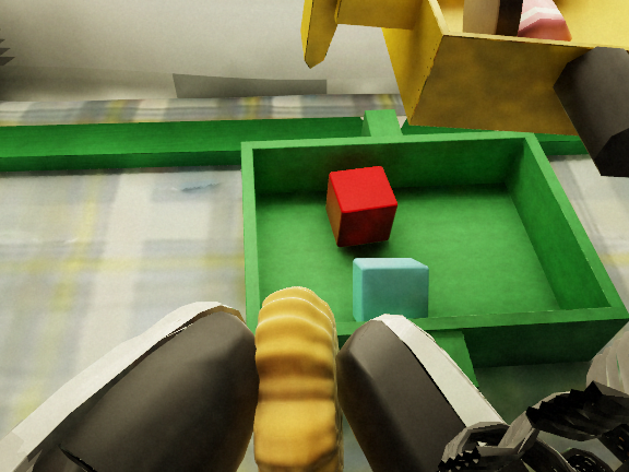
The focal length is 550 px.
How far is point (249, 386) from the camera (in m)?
0.090
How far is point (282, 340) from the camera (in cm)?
9.3
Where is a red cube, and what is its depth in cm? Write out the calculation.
Pixel: (370, 217)
Endpoints: (356, 169), (366, 243)
Size in the image = √((366 − 356)² + (243 − 169)²) = 75 px
True size ≈ 3.8 cm
Distance = focal length × true size ÷ size in the image = 550 × 3.8 ÷ 75 = 27.9 cm
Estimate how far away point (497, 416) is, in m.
0.091
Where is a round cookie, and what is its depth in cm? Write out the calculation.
Pixel: (304, 337)
Endpoints: (260, 379), (336, 379)
Size in the image = 336 − 260 = 76 px
True size ≈ 1.3 cm
Distance = focal length × true size ÷ size in the image = 550 × 1.3 ÷ 76 = 9.4 cm
